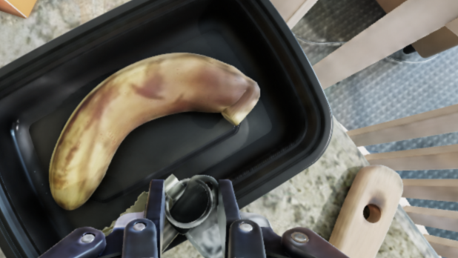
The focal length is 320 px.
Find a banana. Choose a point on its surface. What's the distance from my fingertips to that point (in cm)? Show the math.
Where the fingertips would meet: at (192, 196), depth: about 16.6 cm
Banana: at (138, 97), depth: about 20.8 cm
Forward = object depth - fingertip depth = 20.8 - 16.6 = 4.2 cm
Right of the fingertips: about -3.4 cm
Down from the fingertips: about -5.5 cm
Distance = sqrt(forward^2 + right^2 + down^2) = sqrt(4.2^2 + (-3.4)^2 + (-5.5)^2) = 7.7 cm
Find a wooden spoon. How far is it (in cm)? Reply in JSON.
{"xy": [388, 193], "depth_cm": 22.3}
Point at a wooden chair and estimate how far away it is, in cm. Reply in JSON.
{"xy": [395, 27], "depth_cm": 26.8}
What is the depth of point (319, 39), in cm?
125.4
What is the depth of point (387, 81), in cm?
123.5
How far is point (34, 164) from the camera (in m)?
0.24
